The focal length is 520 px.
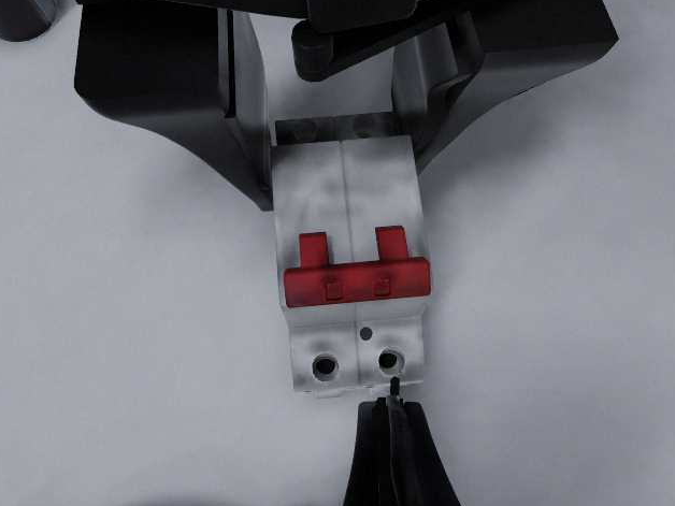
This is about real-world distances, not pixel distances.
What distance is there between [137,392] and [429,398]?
95 millimetres

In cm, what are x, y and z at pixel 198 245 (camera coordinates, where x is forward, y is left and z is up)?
(18.4, 5.0, 0.3)

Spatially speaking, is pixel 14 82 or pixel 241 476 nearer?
pixel 241 476

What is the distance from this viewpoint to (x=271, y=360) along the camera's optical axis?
0.171 meters

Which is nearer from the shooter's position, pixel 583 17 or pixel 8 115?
pixel 583 17

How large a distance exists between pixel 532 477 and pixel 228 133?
0.137 metres

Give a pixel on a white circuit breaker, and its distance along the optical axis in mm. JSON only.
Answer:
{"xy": [360, 342], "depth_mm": 131}

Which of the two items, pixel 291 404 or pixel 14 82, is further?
pixel 14 82

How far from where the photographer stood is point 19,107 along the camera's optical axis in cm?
20.3

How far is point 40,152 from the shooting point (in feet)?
0.644

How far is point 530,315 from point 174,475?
4.97 inches

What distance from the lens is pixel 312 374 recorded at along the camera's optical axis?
13.1cm

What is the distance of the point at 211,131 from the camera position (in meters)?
0.097

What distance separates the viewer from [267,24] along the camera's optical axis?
21.6cm

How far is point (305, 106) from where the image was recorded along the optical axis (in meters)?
0.203

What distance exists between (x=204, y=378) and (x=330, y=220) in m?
0.082

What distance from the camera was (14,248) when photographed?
18.4 cm

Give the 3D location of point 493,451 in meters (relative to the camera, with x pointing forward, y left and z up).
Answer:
(0.162, -0.049, -0.062)
